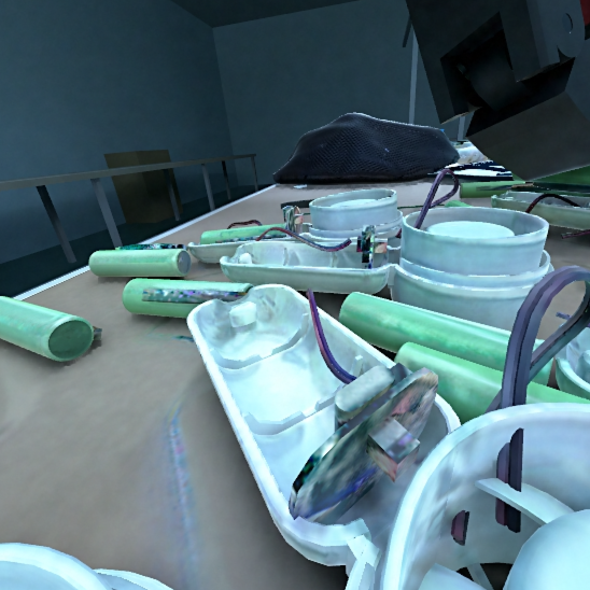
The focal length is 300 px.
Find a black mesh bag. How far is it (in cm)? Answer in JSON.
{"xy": [391, 153], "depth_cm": 39.1}
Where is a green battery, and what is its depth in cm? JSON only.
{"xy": [20, 319], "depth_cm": 9.4}
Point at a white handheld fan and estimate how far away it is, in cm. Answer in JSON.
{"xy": [362, 504], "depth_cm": 4.3}
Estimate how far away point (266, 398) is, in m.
0.06
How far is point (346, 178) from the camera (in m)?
0.40
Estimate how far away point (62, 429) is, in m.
0.07
